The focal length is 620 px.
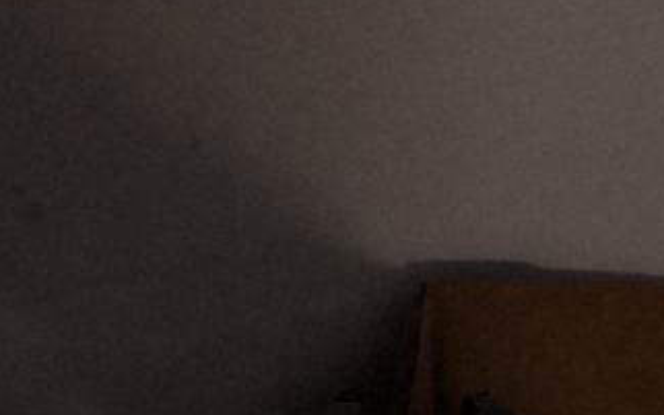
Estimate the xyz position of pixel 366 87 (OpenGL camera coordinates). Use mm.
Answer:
(5, 17, -89)

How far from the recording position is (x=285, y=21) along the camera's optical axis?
87 mm

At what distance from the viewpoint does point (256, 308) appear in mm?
78

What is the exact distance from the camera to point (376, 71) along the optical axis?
0.295 ft

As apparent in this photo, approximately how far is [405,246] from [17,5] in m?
0.06

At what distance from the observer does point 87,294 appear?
73 mm

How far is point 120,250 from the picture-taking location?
0.07m

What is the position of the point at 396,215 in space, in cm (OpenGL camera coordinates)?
(1.0, -0.1, -8.7)

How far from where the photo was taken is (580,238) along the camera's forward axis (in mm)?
97

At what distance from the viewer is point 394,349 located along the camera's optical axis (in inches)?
3.28

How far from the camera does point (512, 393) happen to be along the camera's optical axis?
8.4 cm

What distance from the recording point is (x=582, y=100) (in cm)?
10.3

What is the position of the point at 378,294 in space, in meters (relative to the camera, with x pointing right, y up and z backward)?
(0.007, -0.012, -0.084)

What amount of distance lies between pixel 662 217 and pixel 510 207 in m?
0.03
